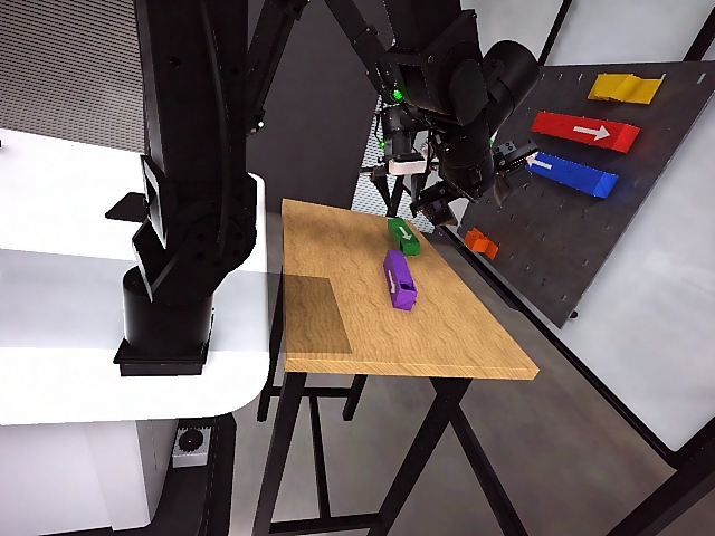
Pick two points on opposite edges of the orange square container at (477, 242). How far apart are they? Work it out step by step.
Physical span ≈ 8.1 cm
Endpoints: (467, 234), (494, 256)
Apparent span = √((494 - 467)² + (256 - 234)²) = 35 px
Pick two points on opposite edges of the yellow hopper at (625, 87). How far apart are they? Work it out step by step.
Physical span ≈ 3.8 cm
Endpoints: (624, 101), (626, 74)
Apparent span = √((626 - 624)² + (101 - 74)²) = 27 px
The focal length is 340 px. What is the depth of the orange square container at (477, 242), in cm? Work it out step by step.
Depth = focal length × physical span / apparent span = 340 × 8.1 / 35 = 78.7 cm
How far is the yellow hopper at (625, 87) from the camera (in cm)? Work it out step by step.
Depth = focal length × physical span / apparent span = 340 × 3.8 / 27 = 47.9 cm
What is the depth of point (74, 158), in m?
0.627
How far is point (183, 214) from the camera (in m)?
0.210
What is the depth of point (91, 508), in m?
0.608
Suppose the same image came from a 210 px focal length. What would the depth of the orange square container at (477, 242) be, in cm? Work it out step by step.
Depth = focal length × physical span / apparent span = 210 × 8.1 / 35 = 48.6 cm
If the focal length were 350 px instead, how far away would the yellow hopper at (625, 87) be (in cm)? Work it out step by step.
Depth = focal length × physical span / apparent span = 350 × 3.8 / 27 = 49.3 cm
